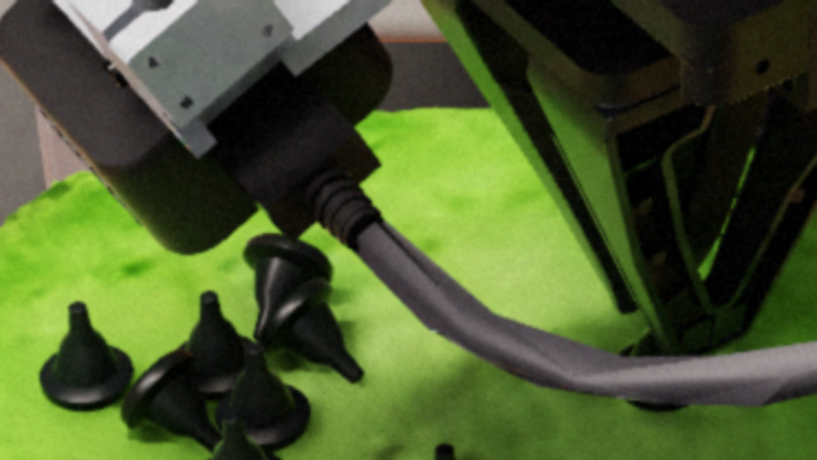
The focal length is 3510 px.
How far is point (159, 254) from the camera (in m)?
0.61
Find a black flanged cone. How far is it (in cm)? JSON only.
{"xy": [78, 366], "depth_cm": 57.5}
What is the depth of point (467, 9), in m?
0.51
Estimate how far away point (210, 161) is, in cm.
47.7
